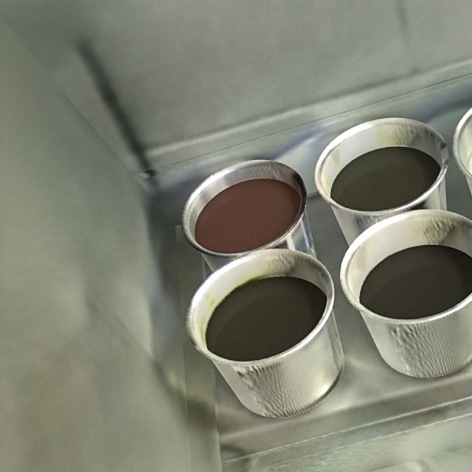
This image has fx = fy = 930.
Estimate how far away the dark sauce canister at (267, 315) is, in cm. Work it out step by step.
Real span ≈ 18.1 cm
Endpoints: (224, 264), (331, 392)
Apparent span = √((331 − 224)² + (392 − 264)²) = 167 px
Distance = focal length × real span ÷ apparent span = 930 × 18.1 ÷ 167 = 100.8 cm
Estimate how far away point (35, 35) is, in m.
1.014
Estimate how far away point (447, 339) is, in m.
0.948
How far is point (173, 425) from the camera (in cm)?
98.9
